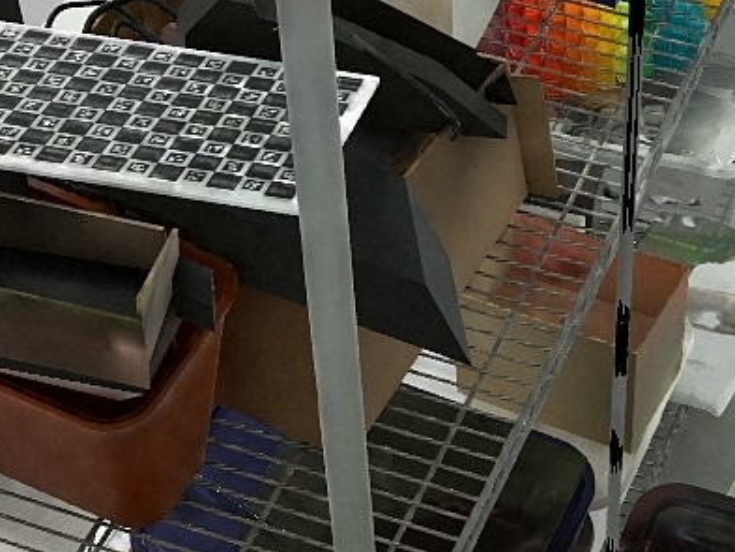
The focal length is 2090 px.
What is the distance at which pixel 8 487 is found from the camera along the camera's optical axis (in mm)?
2559

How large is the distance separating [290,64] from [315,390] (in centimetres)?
59.3

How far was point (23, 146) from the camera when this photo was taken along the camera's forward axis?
4.641 feet

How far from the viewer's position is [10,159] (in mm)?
1399

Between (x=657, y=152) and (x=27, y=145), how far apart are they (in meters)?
0.66

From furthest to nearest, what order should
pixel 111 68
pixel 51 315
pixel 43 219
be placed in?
1. pixel 111 68
2. pixel 43 219
3. pixel 51 315

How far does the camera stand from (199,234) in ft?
4.89

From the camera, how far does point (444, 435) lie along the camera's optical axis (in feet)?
6.88

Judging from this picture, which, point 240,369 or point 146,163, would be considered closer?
point 146,163

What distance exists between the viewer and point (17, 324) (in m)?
1.30

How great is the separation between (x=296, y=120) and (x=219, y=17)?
21.22 inches

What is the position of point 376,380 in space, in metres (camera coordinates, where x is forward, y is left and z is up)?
(1.618, -0.007, -0.081)

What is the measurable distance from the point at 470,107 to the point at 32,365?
0.41m

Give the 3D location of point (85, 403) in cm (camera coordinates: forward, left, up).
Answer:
(152.9, 20.3, -9.2)

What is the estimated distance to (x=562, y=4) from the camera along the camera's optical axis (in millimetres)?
2533

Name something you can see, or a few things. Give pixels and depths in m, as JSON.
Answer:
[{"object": "orange basket", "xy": [14, 367], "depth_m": 1.346}, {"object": "checkerboard calibration board", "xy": [75, 128], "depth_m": 1.438}]

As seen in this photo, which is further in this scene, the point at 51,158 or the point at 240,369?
the point at 240,369

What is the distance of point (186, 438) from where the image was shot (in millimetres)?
1546
